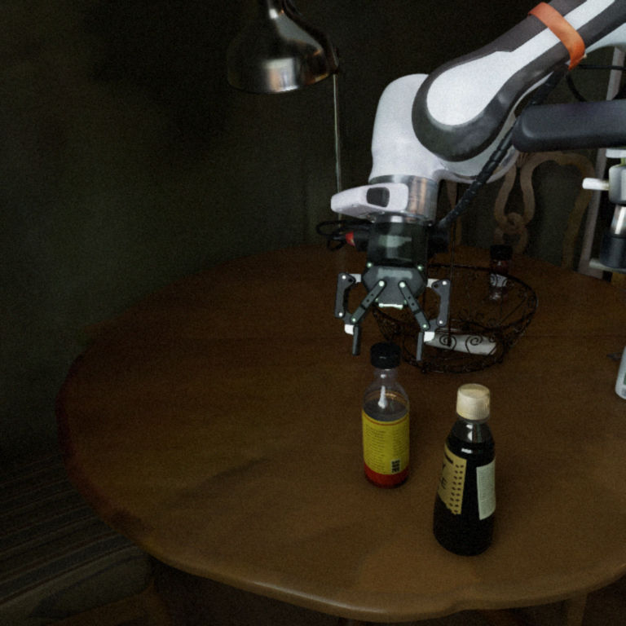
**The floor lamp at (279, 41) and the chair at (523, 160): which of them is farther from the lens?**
chair

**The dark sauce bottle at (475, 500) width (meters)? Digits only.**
0.061

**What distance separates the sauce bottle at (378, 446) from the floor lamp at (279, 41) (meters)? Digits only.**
0.677

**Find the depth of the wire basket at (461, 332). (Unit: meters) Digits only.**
0.940

